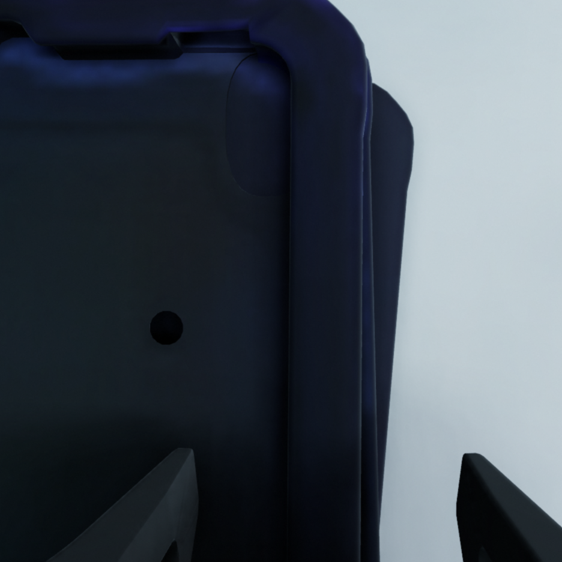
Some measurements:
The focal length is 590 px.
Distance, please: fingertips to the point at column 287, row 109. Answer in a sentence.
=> From the end effector fingertips to the point at column 287, row 109 it is 75 mm.
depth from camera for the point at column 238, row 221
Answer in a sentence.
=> The distance from the camera to the point at column 238, row 221 is 127 mm.
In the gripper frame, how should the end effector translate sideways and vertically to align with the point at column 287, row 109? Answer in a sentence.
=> Aligning the claw with the point at column 287, row 109 in the end effector's frame takes 9 mm left and 56 mm up.
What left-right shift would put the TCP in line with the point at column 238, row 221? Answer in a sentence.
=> The arm's lateral step to align the jaws with the point at column 238, row 221 is 20 mm left.
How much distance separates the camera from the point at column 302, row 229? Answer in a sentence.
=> The point at column 302, row 229 appears at a camera distance of 113 mm.
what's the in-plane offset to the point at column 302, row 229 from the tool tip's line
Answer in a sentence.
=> To face the point at column 302, row 229 head-on, the hand should translate 5 mm left and 38 mm up.
